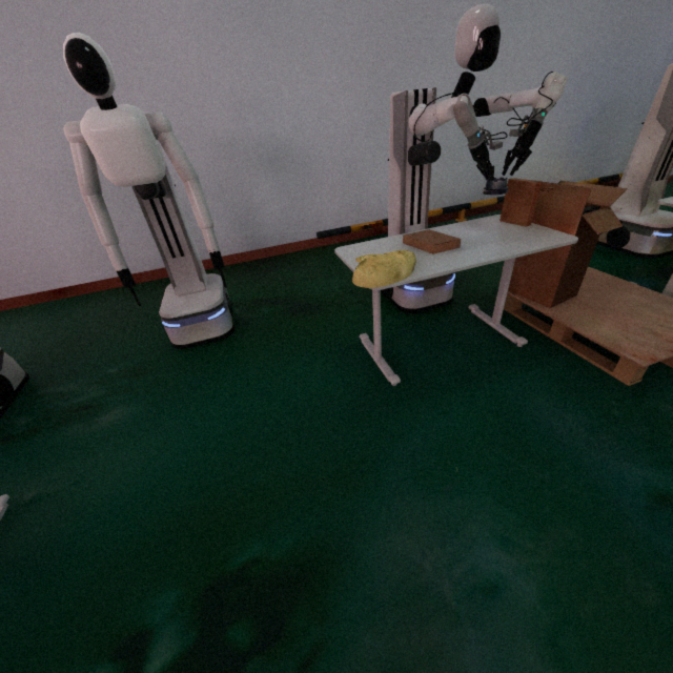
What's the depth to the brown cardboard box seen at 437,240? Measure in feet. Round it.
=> 6 feet
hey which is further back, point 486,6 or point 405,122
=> point 405,122
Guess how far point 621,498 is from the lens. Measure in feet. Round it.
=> 4 feet
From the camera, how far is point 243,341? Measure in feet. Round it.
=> 8 feet
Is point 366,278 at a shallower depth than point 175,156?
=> yes
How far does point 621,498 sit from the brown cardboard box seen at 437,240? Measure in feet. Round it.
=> 5 feet
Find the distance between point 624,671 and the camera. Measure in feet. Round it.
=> 3 feet
